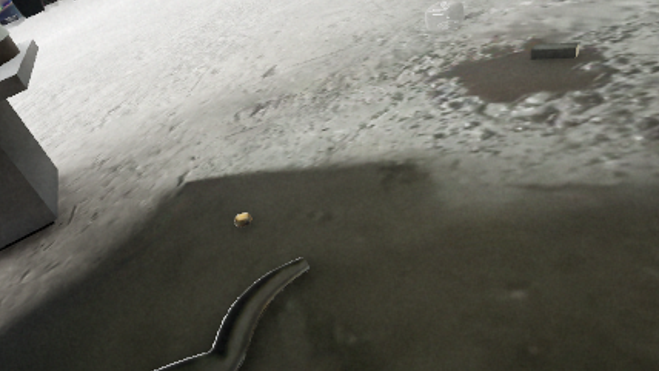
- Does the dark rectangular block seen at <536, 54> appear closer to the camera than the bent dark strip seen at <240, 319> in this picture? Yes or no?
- no
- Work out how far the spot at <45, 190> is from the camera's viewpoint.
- 15.4 inches
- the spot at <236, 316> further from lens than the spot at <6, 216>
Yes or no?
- no
